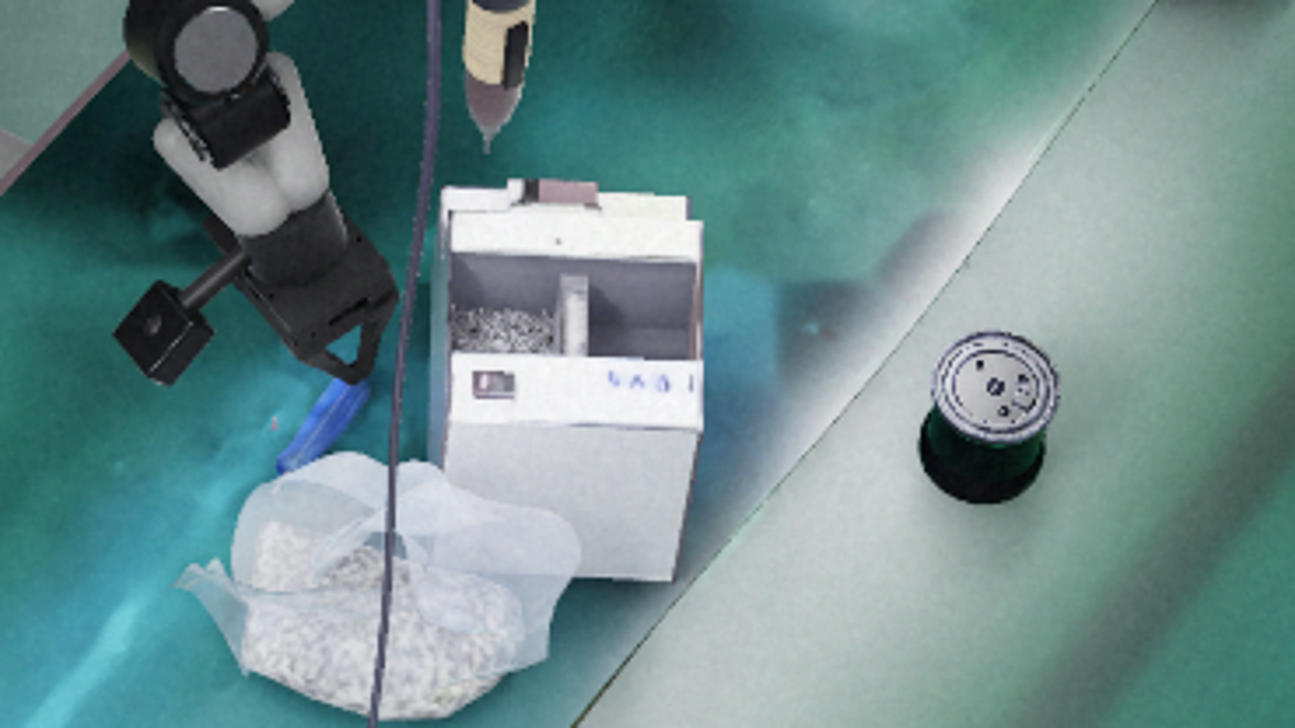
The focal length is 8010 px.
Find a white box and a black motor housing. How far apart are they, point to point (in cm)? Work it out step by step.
White box: at (526, 439), depth ~ 429.7 cm
Black motor housing: at (974, 428), depth ~ 441.2 cm
Offset across the image ~ 24.9 cm
Depth offset = 441.2 - 429.7 = 11.5 cm
Total distance = sqrt(offset across the image**2 + depth offset**2) = sqrt(24.9**2 + 11.5**2) = 27.4 cm
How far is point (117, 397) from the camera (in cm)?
446.9
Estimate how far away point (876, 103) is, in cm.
459.8
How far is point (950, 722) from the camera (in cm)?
439.6
